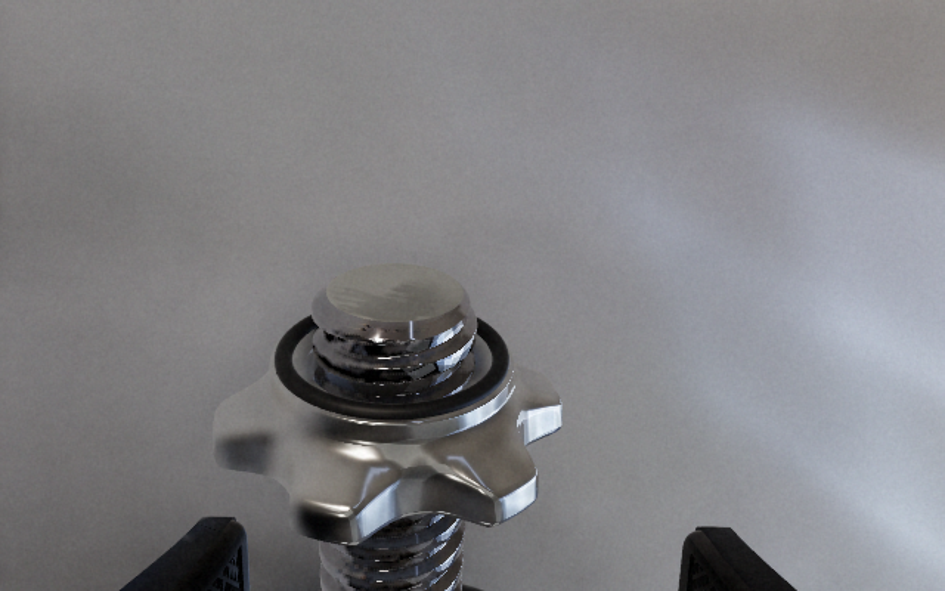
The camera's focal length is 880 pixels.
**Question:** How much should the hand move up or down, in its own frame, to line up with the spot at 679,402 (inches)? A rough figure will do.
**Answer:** down by 1 in

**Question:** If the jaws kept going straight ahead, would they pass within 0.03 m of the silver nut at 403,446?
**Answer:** yes

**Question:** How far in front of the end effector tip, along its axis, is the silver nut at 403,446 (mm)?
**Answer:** 7 mm

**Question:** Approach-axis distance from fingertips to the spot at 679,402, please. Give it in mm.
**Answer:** 122 mm

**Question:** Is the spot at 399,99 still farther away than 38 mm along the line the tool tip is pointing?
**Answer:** yes

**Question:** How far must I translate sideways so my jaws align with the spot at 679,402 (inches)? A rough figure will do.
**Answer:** right by 2 in

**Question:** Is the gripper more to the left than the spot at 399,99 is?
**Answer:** no

